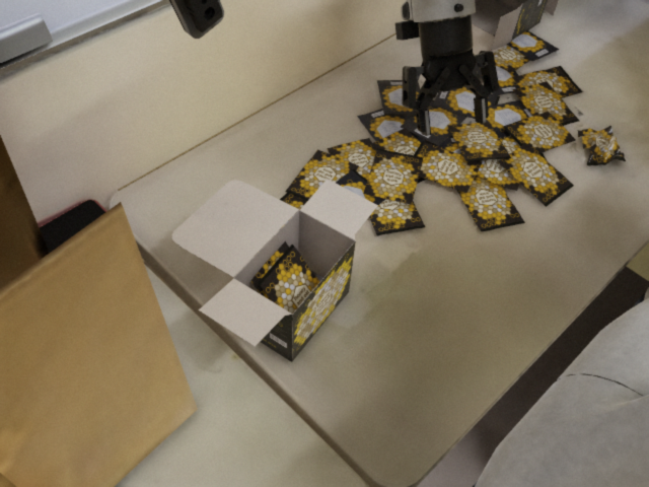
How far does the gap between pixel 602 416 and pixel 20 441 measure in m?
0.428

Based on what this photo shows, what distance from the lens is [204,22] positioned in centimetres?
32.9

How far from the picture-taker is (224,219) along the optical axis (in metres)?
0.837

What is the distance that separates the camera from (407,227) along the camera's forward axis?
0.980m

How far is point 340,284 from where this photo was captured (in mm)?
856

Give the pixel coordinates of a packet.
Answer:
(486, 141)

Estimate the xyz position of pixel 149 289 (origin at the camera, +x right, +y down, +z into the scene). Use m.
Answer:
(-0.143, 0.038, 0.544)

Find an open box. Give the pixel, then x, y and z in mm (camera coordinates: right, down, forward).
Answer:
(224, 216), at (-126, -34, 841)

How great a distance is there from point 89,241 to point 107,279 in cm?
5.0

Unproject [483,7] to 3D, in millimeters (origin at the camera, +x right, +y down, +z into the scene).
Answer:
(327, -486, 1369)

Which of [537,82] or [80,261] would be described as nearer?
[80,261]

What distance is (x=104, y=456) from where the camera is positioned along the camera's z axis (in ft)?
2.173

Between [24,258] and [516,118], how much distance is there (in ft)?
2.653

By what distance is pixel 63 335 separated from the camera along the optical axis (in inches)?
19.11

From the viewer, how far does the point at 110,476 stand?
703mm

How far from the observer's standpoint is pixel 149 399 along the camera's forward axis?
0.665m

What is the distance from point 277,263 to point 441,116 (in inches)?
18.41

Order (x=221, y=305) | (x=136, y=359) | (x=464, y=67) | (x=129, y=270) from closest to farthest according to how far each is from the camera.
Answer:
(x=129, y=270), (x=136, y=359), (x=221, y=305), (x=464, y=67)

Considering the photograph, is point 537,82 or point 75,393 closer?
point 75,393
